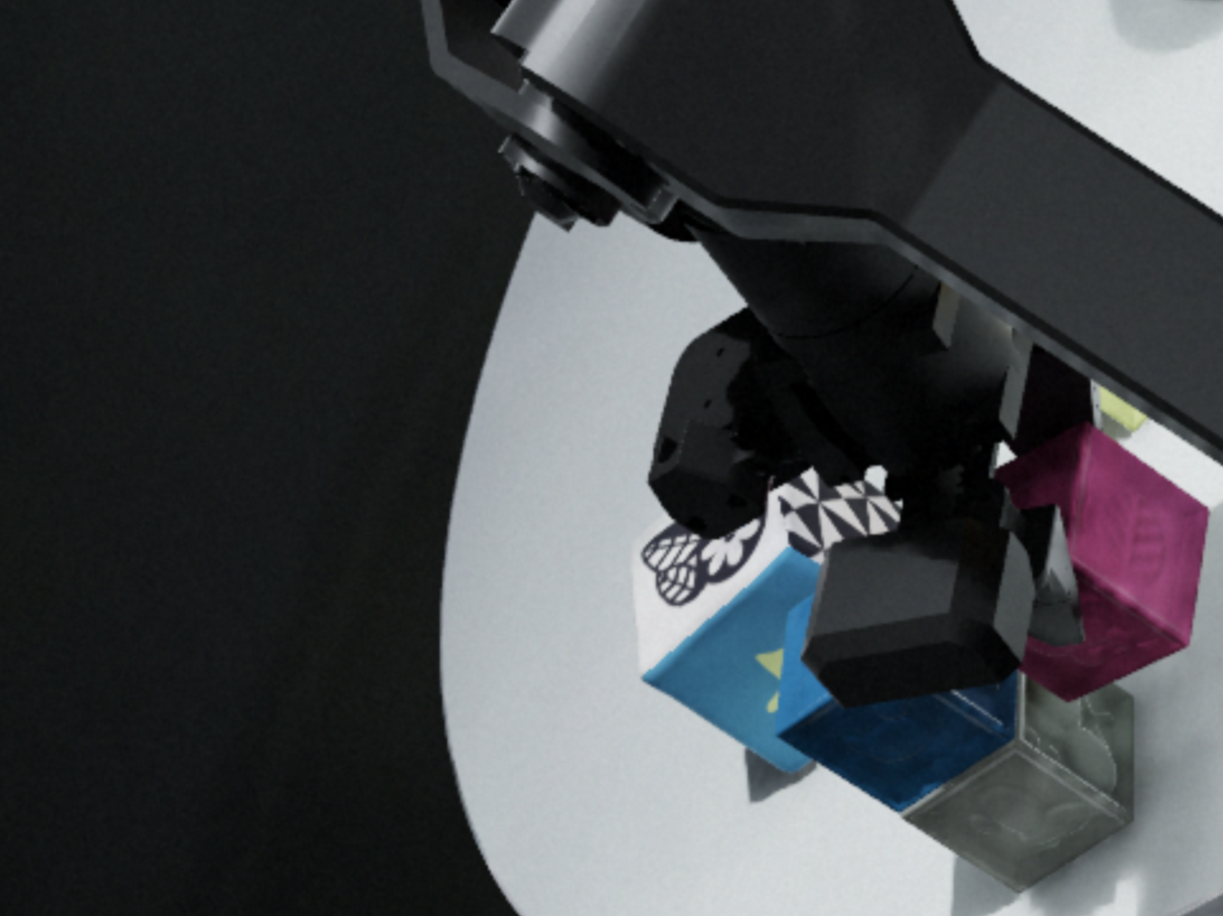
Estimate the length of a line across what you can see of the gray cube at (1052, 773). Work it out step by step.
Physical span ≈ 7.7 cm
Edges: (974, 867), (1123, 689)
Span in the image = √((1123 - 974)² + (867 - 689)²) = 232 px
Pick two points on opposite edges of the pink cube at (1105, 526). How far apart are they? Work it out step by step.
Physical span ≈ 7.7 cm
Edges: (1094, 427), (1123, 676)
Span in the image = √((1123 - 1094)² + (676 - 427)²) = 251 px
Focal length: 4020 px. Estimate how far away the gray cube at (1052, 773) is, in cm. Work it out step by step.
Depth = focal length · physical span / span in the image = 4020 · 7.7 / 232 = 133.4 cm
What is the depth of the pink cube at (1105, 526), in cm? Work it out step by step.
Depth = focal length · physical span / span in the image = 4020 · 7.7 / 251 = 123.3 cm
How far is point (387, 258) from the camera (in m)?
2.218
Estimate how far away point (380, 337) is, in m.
2.237
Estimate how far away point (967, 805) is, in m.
1.291
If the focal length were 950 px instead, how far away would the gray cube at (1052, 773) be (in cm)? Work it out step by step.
Depth = focal length · physical span / span in the image = 950 · 7.7 / 232 = 31.5 cm
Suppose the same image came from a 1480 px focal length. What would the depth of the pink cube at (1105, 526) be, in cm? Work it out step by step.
Depth = focal length · physical span / span in the image = 1480 · 7.7 / 251 = 45.4 cm
